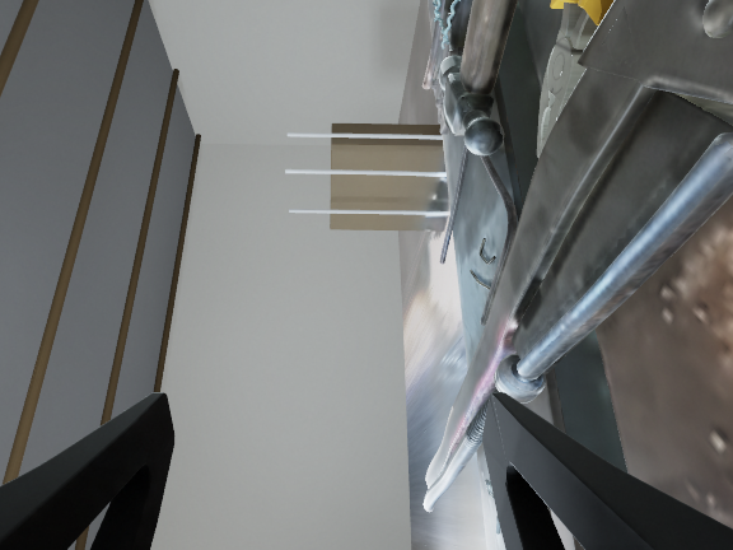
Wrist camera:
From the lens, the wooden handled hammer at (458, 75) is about 391 mm away.
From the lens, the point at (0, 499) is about 61 mm away.
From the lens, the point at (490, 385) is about 339 mm away.
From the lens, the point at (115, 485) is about 79 mm away.
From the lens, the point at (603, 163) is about 183 mm away.
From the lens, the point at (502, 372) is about 284 mm away.
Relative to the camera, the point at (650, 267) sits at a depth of 173 mm.
